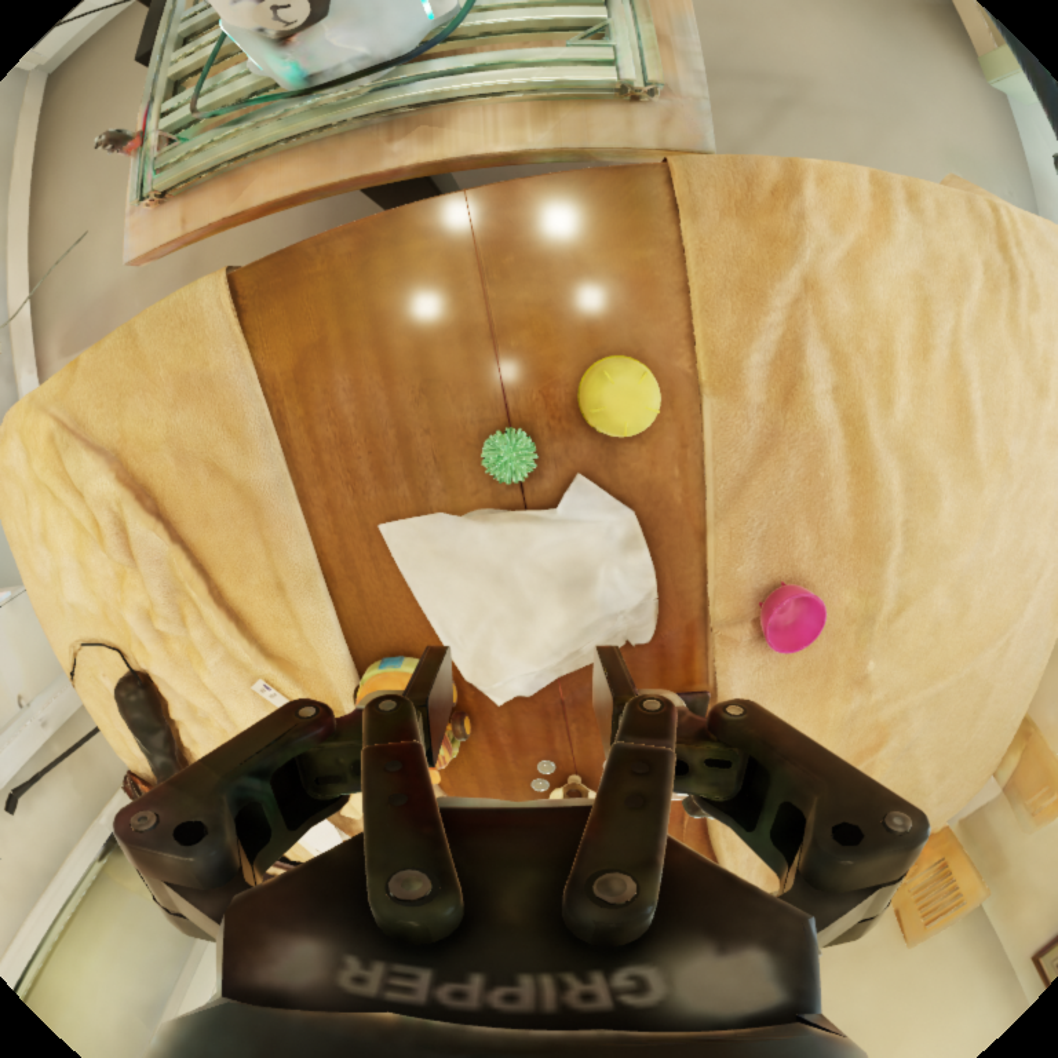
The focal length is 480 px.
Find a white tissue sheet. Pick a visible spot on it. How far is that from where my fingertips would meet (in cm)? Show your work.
Where the fingertips would meet: at (522, 671), depth ~ 14.9 cm
White tissue sheet: at (543, 580), depth ~ 37.7 cm
Forward = object depth - fingertip depth = 37.7 - 14.9 = 22.8 cm
Right of the fingertips ~ 1.4 cm
Down from the fingertips ~ -0.5 cm
Total distance = sqrt(forward**2 + right**2 + down**2) = sqrt(22.8**2 + 1.4**2 + (-0.5)**2) = 22.8 cm
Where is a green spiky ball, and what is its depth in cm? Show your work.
Pixel: (504, 455)
Edges: (482, 460), (533, 452)
Size in the image = sqrt((533 - 482)**2 + (460 - 452)**2) = 52 px
Real size ~ 3.5 cm
Distance = focal length * real size / size in the image = 480 * 3.5 / 52 = 32.3 cm
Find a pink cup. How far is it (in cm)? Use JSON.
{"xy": [791, 630], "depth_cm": 37.8}
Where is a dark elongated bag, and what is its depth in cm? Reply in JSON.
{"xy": [153, 736], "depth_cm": 43.0}
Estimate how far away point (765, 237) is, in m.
0.27
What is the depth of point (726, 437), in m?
0.33
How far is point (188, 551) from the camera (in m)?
0.38
